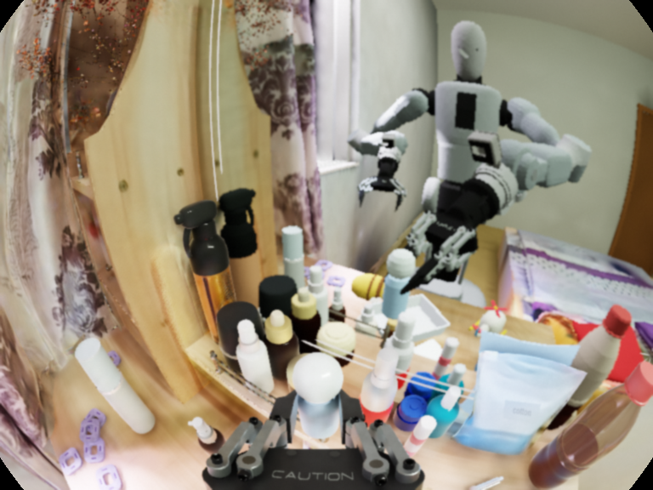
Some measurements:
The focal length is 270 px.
Less than 8 inches from the camera: is that where the orange black pump bottle at (216, 288) is? Yes or no?
No

what depth is the brown drink bottle at (541, 456) at
In inches, please.
About 5.8 inches from the camera.

For this image, determine the depth of point (167, 340). In inches, please.
Estimated at 12.1 inches.

How far is point (537, 132) from where the picture was taken in inches?
Looks like 4.8 inches.

depth of point (330, 152)
In inches, please.
Roughly 8.1 inches from the viewpoint.

I'd like to know which is nearer the camera: point (300, 270) or point (347, 425).
The closer one is point (347, 425).

Quick one: depth of point (510, 37) in inches?
Estimated at 4.1 inches.

Judging from the image, how far is the brown drink bottle at (541, 456) from point (537, 132) in inches?
Roughly 11.9 inches.

